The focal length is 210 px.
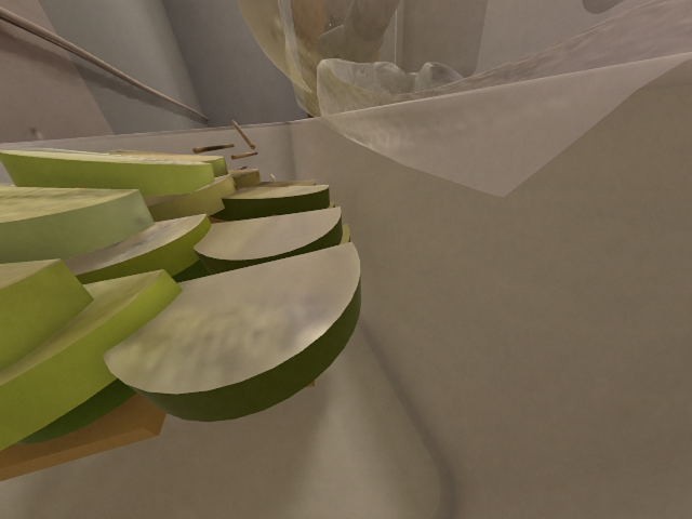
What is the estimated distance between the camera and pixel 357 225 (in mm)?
107

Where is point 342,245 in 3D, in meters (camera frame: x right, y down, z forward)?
(-0.001, -0.004, 0.054)

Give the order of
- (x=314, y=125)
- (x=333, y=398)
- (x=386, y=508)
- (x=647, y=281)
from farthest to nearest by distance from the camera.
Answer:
(x=314, y=125)
(x=333, y=398)
(x=386, y=508)
(x=647, y=281)

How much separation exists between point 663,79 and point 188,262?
0.309ft

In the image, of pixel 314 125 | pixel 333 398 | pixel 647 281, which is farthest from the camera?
pixel 314 125

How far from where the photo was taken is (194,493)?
0.071m

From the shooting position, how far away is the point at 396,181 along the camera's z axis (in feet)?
0.229

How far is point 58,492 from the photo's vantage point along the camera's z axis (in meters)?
0.074

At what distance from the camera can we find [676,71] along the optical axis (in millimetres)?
22

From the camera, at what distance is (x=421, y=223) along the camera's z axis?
62 mm

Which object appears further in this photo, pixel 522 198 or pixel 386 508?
pixel 386 508

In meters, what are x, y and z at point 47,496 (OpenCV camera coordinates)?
(-0.106, 0.084, 0.073)

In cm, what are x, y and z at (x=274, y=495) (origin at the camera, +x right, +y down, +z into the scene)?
(-2.4, 8.0, 7.0)

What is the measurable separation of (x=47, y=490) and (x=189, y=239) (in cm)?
10.9

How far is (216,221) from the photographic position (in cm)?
9.8

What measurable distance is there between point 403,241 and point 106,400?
0.083 m

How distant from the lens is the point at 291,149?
235mm

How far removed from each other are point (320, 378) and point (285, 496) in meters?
0.039

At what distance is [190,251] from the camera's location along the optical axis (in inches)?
2.46

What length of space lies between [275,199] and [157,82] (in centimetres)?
165.2

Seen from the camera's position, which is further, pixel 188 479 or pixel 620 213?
pixel 188 479

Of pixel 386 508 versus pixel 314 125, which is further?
pixel 314 125

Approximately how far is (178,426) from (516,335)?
0.422 ft
